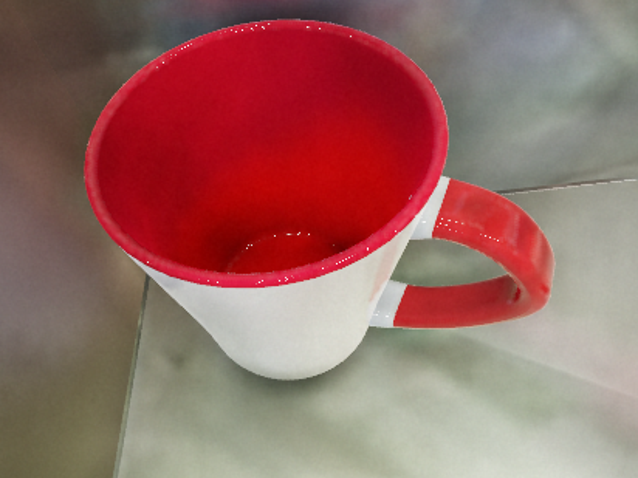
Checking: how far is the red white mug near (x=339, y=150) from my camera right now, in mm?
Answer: 161
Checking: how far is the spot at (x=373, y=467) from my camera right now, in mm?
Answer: 165
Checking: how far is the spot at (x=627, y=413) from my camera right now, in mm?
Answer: 177
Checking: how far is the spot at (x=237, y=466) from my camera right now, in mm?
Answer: 163
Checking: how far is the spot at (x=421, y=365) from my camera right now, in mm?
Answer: 185
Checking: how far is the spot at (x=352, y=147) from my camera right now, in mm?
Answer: 155
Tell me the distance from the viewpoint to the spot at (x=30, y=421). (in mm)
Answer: 118
